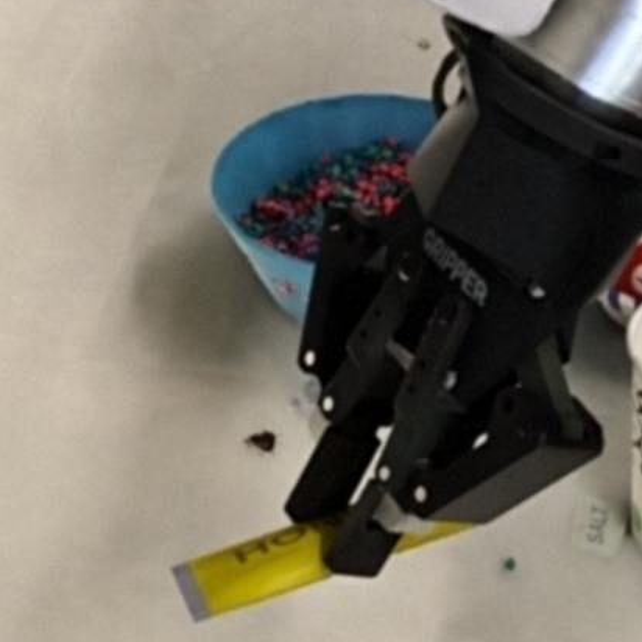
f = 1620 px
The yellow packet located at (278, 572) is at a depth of 542 mm.
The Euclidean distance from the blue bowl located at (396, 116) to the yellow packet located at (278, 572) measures 469 mm.
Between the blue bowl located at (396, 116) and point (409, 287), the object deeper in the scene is the blue bowl located at (396, 116).
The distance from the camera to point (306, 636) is 724 mm.
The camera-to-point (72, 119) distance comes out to 1069 mm.
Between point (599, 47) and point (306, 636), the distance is 361 mm.
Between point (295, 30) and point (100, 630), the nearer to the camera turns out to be point (100, 630).
